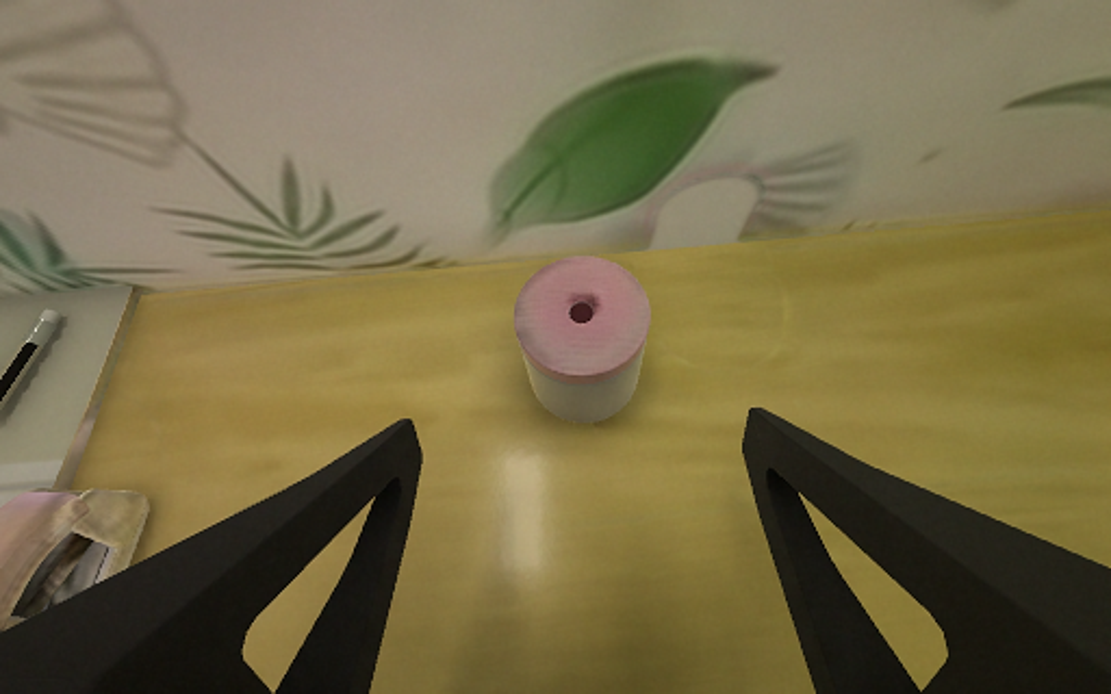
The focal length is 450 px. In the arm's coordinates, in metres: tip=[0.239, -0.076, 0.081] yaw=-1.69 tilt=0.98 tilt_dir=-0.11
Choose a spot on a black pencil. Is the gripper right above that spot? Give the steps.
Black pencil: at (48, 326)
Where the gripper would land: (583, 476)
Gap right in the image ≈ -0.260 m
Gap up in the image ≈ 0.076 m
Image right, in the arm's axes = (cos(yaw), sin(yaw)) = (cos(-1.69), sin(-1.69)) = (-0.119, -0.993)
Image up, in the arm's axes = (-sin(yaw), cos(yaw)) = (0.993, -0.119)
Move = gap right * image right + gap up * image up = -0.260 * (-0.119, -0.993) + 0.076 * (0.993, -0.119) = (0.106, 0.249) m
Target = tip + move = (0.239, -0.076) + (0.106, 0.249) = (0.345, 0.173) m
Length of the move = sqrt(0.106^2 + 0.249^2) = 0.271 m
Lined up (within 0.02 m)? 0.271 >= 0.02, so no
